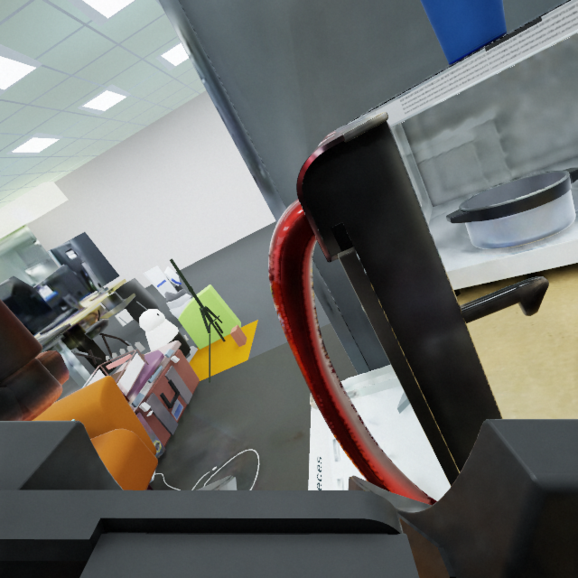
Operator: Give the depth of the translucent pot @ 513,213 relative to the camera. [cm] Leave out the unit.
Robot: 42.6
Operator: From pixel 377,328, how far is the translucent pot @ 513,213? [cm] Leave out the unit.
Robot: 39.6
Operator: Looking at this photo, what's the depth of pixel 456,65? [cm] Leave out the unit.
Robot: 37.4
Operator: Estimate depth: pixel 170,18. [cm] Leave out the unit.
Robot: 78.1
